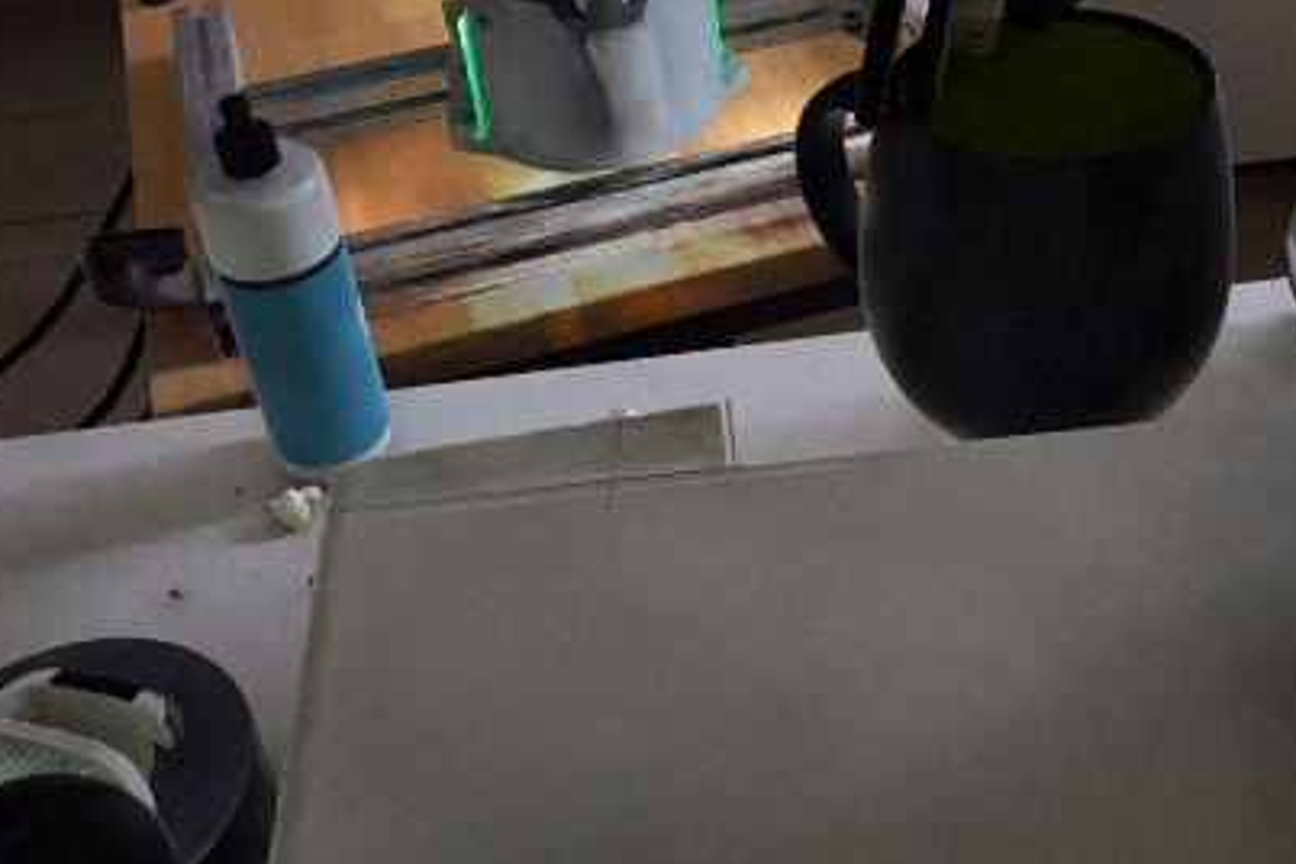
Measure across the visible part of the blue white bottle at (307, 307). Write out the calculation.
True size ≈ 6.1 cm
Endpoints: (232, 329), (357, 293)
Size in the image = √((357 - 232)² + (329 - 293)²) = 130 px
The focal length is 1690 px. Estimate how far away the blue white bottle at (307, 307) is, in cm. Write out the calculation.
Depth = focal length · true size / size in the image = 1690 · 6.1 / 130 = 79.3 cm
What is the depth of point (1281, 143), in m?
2.24
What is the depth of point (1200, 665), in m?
0.35
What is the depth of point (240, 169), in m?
0.77
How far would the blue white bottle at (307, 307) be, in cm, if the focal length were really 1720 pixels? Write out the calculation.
Depth = focal length · true size / size in the image = 1720 · 6.1 / 130 = 80.7 cm
